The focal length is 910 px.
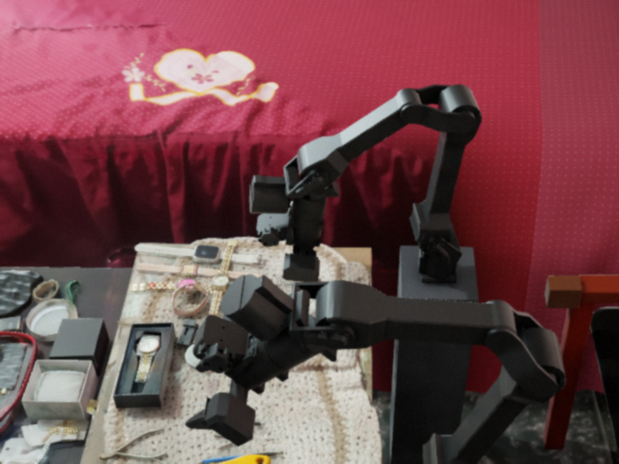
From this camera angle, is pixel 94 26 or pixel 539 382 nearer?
pixel 539 382

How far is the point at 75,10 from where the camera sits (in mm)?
2294

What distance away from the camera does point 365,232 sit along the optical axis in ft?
6.085

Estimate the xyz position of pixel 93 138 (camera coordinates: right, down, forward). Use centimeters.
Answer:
(-44.0, -19.0, 185.9)

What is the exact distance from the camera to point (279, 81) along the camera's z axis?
2005mm

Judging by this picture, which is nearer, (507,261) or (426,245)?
(426,245)

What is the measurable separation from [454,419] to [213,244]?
2.054ft

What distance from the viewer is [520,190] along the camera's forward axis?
1.786 m

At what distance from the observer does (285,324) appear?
105.0 cm

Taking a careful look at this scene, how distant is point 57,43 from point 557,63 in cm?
115.4

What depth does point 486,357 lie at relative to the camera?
2.036 m

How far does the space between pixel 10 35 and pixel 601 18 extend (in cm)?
141.2

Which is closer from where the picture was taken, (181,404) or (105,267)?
(181,404)

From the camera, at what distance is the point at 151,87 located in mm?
1996

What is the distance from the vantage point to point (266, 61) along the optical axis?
2072 mm

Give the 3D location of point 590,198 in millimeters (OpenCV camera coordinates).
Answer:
(548, -65, 1783)

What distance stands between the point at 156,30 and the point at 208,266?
0.731 metres
